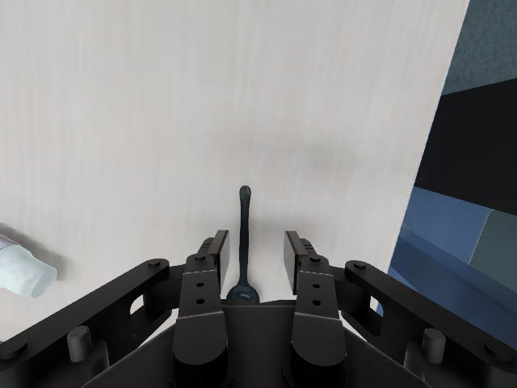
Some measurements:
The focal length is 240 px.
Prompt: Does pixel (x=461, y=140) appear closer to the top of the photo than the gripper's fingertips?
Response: Yes

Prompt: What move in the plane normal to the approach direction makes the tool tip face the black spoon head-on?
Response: Left 1.6 centimetres, then down 6.4 centimetres

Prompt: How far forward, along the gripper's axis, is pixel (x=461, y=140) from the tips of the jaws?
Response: Approx. 18.1 centimetres

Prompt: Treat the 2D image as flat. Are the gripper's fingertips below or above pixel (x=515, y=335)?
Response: Above

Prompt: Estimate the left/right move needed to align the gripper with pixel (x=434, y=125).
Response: Right 27.0 centimetres

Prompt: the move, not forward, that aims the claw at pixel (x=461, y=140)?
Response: Right 26.7 centimetres, then up 6.9 centimetres

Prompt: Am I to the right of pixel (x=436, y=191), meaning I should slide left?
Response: No

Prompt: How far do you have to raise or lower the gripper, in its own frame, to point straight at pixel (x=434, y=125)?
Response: Up 9.1 centimetres

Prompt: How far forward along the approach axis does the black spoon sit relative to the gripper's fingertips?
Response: Approx. 5.0 centimetres

